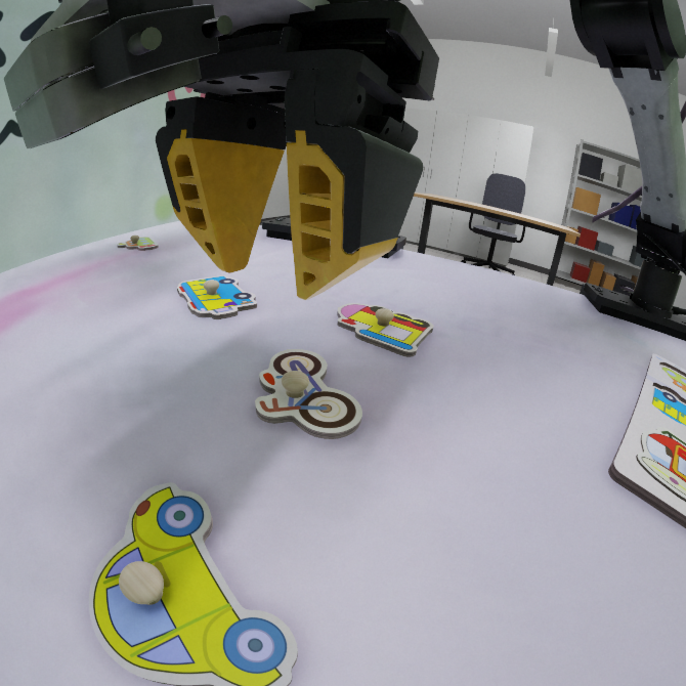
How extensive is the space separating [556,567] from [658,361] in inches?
10.38

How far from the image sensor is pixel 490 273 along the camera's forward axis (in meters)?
0.43

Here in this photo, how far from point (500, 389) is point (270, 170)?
6.64 inches

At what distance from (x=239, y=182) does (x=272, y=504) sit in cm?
12.6

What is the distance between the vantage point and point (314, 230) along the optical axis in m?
0.11

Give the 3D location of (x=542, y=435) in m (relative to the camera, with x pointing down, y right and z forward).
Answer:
(0.047, 0.098, 0.151)

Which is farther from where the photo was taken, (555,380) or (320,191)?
(555,380)

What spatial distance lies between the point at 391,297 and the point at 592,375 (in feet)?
0.59

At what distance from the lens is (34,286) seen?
0.824 feet

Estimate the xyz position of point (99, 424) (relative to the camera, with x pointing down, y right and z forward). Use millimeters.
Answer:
(37, -108, 127)

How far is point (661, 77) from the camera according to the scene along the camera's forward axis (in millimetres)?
136

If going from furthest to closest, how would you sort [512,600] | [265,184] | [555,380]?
[555,380] > [265,184] > [512,600]

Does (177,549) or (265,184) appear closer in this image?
(177,549)

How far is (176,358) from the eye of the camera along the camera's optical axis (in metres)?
0.18

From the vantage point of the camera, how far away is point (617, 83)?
0.18 m

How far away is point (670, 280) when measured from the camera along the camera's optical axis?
292 mm

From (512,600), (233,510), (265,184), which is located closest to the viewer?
(512,600)

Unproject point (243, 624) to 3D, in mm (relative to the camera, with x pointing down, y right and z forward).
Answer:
(73, -27, 68)

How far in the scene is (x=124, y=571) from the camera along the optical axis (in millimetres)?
65

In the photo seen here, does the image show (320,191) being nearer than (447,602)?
No

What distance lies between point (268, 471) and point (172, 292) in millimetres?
202

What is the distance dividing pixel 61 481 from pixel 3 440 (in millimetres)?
47

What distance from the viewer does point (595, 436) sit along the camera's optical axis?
0.15 meters
